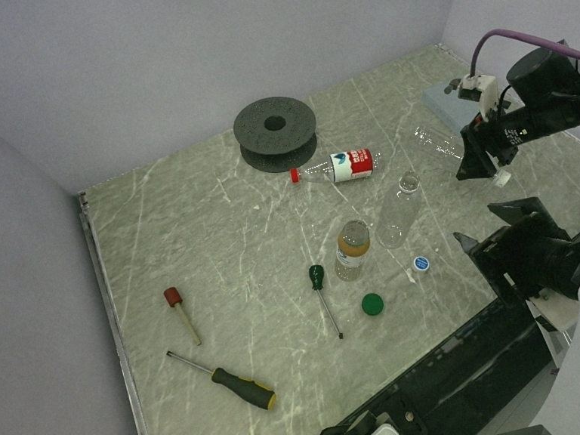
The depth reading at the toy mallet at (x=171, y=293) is 574 millimetres.
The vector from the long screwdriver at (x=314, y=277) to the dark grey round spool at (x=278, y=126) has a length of 413 millimetres.
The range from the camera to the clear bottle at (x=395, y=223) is 499 millimetres.
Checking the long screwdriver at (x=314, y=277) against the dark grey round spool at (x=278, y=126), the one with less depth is the long screwdriver.
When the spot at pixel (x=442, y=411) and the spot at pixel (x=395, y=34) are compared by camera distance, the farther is the spot at pixel (x=395, y=34).
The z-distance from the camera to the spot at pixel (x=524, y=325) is 481 millimetres.
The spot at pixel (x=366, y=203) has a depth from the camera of 653 millimetres.
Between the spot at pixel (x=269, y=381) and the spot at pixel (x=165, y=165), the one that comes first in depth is the spot at pixel (x=269, y=381).
